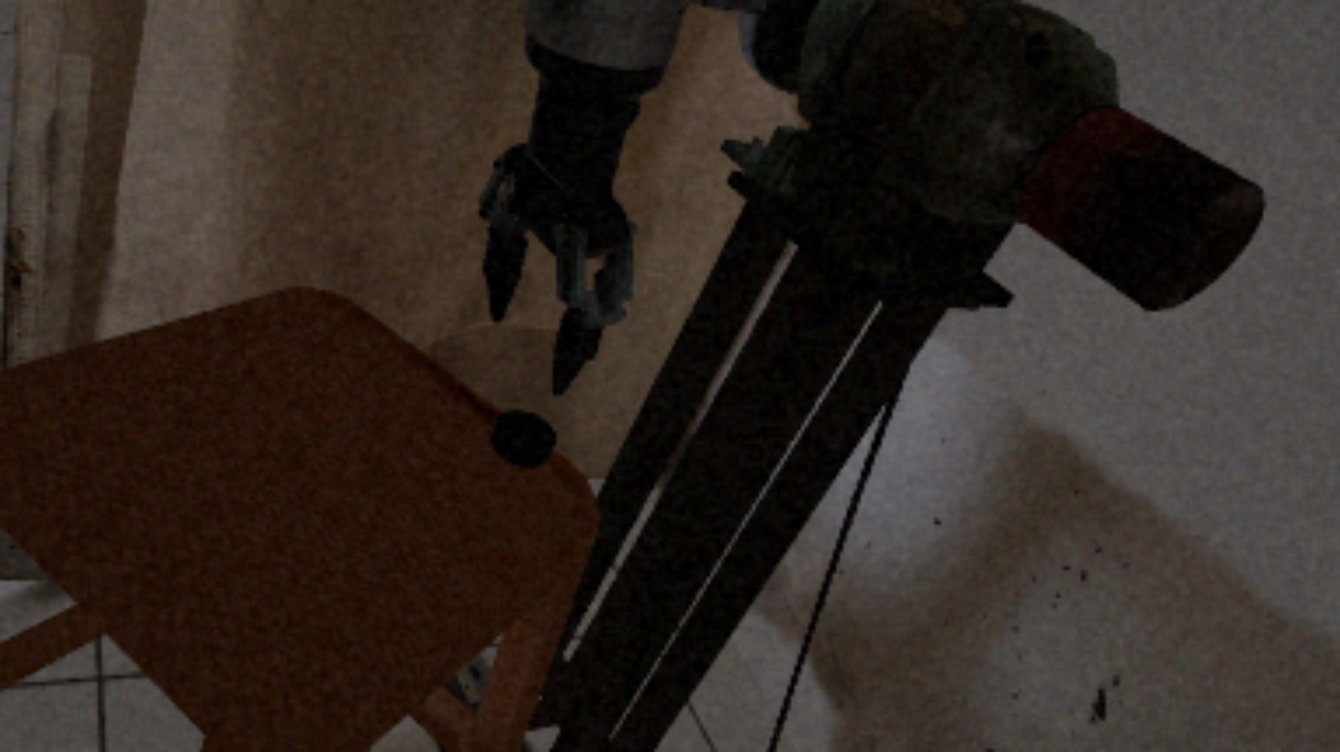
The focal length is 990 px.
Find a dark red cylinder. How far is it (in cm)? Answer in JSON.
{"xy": [1110, 194], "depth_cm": 52.0}
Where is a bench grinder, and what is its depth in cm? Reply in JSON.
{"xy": [907, 36], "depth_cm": 60.5}
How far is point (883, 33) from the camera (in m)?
0.620
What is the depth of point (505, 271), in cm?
59.1
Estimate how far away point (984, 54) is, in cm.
56.6
